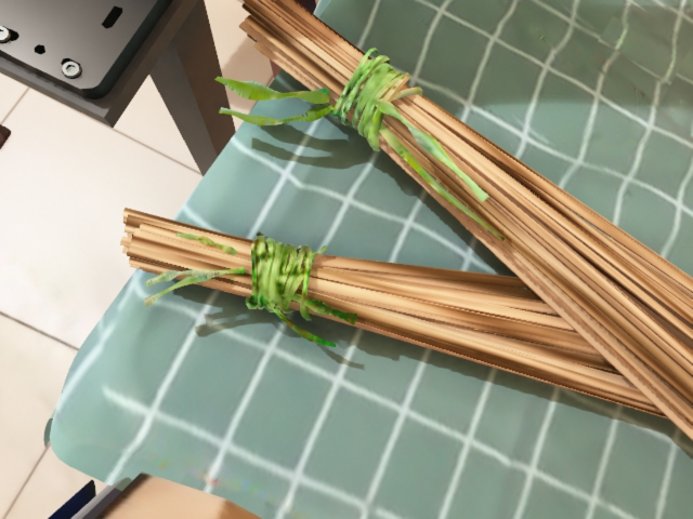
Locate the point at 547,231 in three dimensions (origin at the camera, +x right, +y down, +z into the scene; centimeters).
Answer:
(9.8, -1.4, 20.3)

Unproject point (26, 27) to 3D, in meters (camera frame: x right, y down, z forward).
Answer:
(-0.167, -0.121, 0.217)

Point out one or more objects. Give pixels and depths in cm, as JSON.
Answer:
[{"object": "green binding", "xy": [273, 275], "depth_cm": 19.2}]

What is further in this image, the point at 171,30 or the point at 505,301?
the point at 171,30

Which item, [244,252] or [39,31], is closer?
[244,252]

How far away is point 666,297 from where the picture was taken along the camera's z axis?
0.666ft

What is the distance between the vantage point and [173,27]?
0.247 m

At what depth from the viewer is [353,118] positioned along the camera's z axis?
0.215 m

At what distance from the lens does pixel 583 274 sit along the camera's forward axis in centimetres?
20.2

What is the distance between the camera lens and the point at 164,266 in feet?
0.636

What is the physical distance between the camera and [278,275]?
0.194m

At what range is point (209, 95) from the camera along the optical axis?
0.382 metres

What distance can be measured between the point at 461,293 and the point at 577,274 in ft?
0.183

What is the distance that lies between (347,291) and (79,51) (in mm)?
190

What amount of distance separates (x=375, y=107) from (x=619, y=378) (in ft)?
0.626

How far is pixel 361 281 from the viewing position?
203 millimetres

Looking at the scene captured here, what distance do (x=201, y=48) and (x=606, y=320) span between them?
33.6 centimetres

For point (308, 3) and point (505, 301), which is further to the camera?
point (308, 3)
